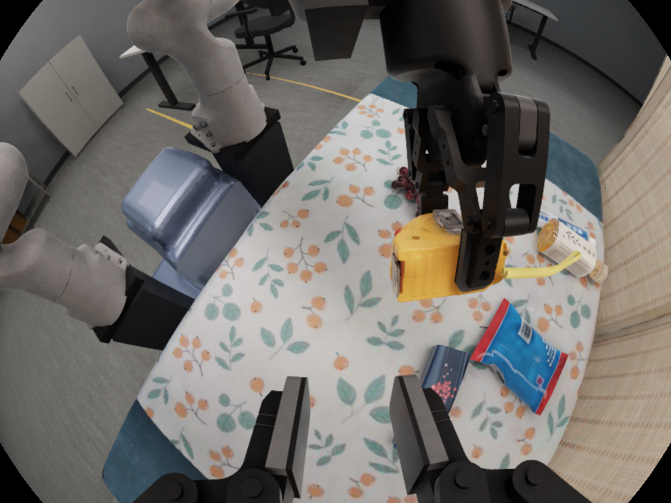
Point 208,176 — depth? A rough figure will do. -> 22 in
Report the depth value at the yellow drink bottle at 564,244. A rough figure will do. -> 14 in
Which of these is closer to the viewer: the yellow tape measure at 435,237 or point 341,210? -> the yellow tape measure at 435,237
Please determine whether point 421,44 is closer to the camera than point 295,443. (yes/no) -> no
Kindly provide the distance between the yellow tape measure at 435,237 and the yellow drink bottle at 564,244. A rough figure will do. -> 16 in
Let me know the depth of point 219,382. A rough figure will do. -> 14 in
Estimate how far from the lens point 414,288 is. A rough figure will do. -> 6 in
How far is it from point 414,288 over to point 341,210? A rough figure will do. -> 14 in
